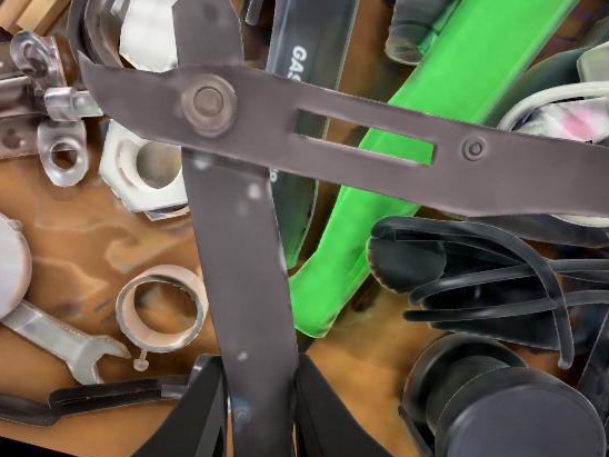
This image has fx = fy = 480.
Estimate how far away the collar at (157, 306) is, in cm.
16.2
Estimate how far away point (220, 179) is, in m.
0.088
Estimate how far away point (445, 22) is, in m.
0.153
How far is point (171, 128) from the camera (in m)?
0.083
